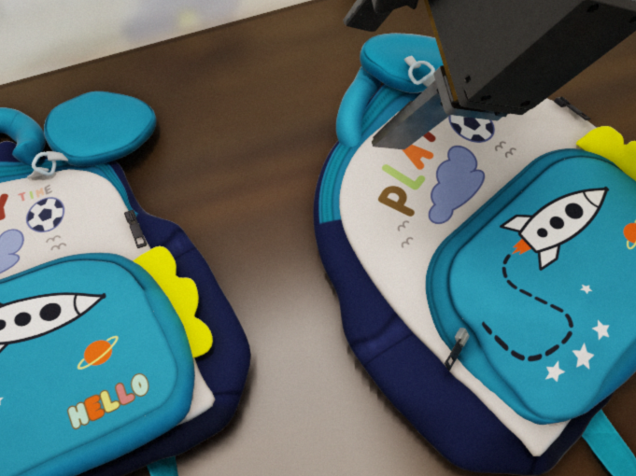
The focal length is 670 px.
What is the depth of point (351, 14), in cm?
45.1
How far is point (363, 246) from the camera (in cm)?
51.4
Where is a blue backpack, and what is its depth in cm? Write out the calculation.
Location: (466, 310)
Edge pixels: (399, 411), (605, 126)
Apparent size = √((605 - 399)² + (411 - 126)²) = 352 px
True size ≈ 27.0 cm
Depth = focal length × true size / apparent size = 670 × 27.0 / 352 = 51.4 cm
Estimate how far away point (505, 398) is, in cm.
44.8
